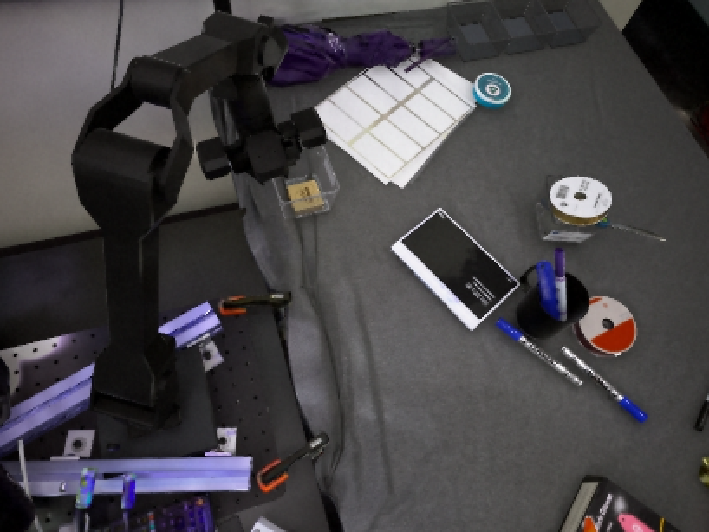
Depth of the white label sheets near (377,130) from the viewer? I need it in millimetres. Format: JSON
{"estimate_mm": 982}
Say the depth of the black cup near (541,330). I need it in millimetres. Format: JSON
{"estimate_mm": 786}
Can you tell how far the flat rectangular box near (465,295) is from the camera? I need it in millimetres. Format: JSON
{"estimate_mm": 839}
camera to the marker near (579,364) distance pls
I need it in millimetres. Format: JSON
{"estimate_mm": 813}
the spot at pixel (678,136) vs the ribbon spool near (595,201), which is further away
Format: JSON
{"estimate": "spot at pixel (678,136)"}
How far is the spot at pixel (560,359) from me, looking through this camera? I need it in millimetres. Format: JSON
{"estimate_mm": 826}
